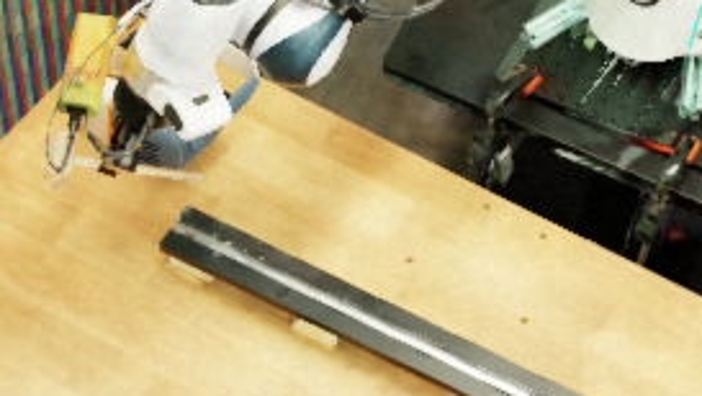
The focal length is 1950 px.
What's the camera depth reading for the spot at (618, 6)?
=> 2.5 meters
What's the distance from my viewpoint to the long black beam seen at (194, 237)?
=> 2.3 meters
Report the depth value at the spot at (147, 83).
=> 2.1 meters
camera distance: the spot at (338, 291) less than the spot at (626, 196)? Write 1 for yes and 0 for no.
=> 1
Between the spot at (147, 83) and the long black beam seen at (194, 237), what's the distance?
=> 0.3 meters
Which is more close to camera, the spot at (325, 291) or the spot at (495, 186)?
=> The spot at (325, 291)
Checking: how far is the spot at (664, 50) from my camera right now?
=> 2.5 meters
